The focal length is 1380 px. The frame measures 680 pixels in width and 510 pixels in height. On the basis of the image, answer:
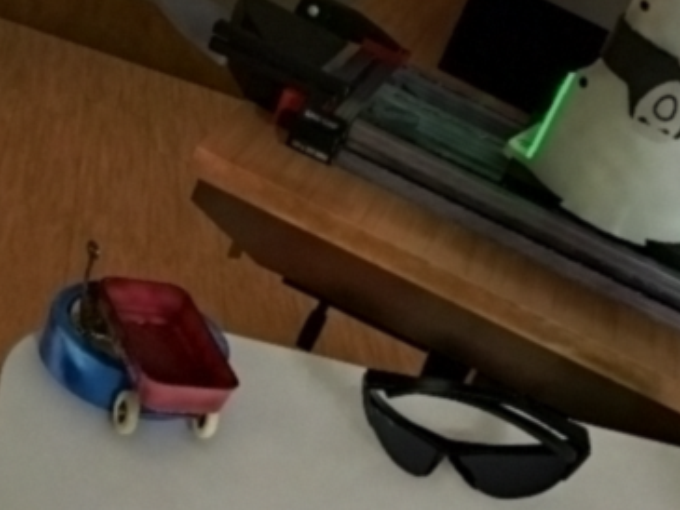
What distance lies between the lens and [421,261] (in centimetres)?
99.6

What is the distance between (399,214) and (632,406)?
22.6 cm

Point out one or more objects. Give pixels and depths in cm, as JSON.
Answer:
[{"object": "red toy wagon", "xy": [157, 321], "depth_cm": 74.9}, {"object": "black sunglasses", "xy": [498, 466], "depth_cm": 78.4}]

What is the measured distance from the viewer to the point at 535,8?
1.362 meters

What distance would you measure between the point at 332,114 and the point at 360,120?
0.023 metres

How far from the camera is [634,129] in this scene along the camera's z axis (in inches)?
40.11

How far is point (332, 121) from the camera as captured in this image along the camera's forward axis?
3.422 ft

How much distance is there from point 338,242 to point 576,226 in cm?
18.4

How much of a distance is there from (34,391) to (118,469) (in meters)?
0.066

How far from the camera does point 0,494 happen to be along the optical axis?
2.041 ft

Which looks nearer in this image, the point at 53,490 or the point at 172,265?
the point at 53,490

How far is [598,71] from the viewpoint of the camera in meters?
1.047

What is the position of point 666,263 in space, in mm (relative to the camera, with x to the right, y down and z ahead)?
(251, 6, 1045)

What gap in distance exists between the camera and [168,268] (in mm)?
2431

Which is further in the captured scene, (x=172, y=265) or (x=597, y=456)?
(x=172, y=265)

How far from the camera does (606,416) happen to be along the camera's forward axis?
1012 mm

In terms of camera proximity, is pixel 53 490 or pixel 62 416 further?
pixel 62 416

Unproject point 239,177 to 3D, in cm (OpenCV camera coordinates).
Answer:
(-7.2, -5.5, 100.5)
